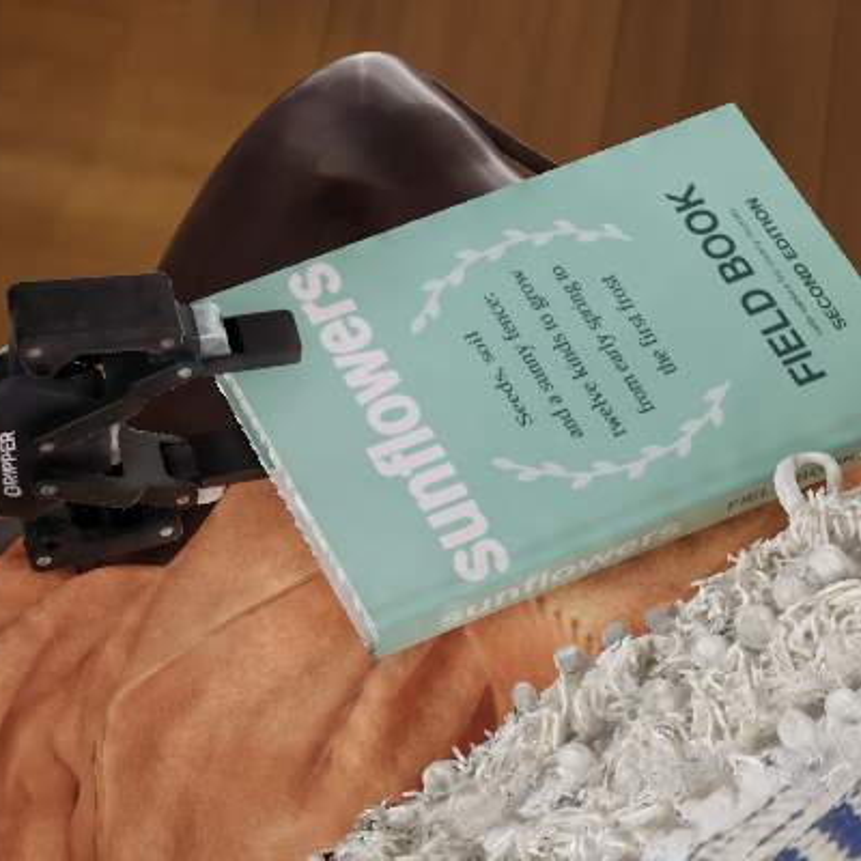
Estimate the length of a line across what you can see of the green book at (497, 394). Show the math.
Physical size ≈ 24.5 cm
Edges: (273, 485), (843, 255)
Size in pixels = √((843 - 273)² + (485 - 255)²) = 615 px
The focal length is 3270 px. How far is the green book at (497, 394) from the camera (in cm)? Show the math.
Depth = focal length · physical size / size in pixels = 3270 · 24.5 / 615 = 130.3 cm
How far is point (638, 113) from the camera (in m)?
2.539
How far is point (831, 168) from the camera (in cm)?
251.2
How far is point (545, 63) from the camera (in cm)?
256.7
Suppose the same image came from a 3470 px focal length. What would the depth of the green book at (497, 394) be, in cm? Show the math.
Depth = focal length · physical size / size in pixels = 3470 · 24.5 / 615 = 138.2 cm
